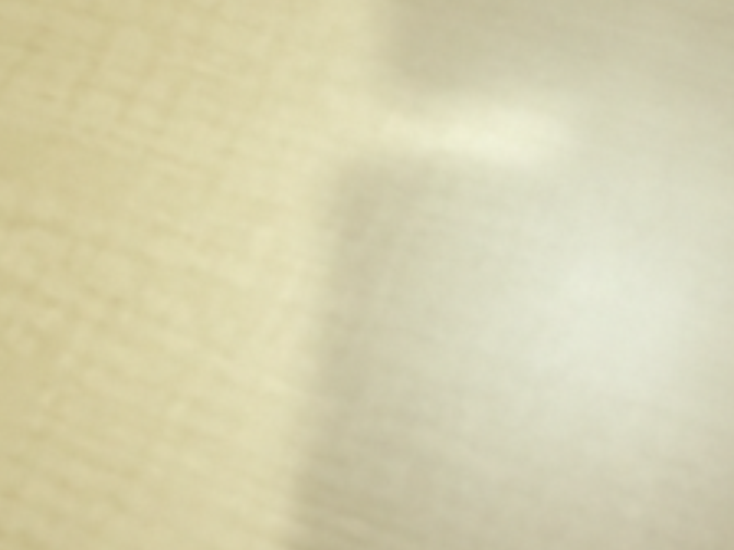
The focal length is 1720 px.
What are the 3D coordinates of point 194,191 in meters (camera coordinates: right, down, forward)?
(-0.033, -0.016, 0.326)

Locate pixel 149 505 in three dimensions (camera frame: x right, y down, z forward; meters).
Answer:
(-0.038, 0.040, 0.297)

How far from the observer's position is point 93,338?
1.021 feet

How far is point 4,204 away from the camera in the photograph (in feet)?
1.062

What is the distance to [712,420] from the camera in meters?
0.306

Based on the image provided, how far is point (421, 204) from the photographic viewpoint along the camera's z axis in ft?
1.068

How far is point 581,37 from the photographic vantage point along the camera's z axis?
0.344m

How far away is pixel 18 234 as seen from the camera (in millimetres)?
321

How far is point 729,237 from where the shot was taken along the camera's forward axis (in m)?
0.324

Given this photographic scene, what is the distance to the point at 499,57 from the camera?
34.1cm

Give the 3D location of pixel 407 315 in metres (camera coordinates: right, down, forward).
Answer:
(0.007, 0.007, 0.315)

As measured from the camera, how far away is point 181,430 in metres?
0.303
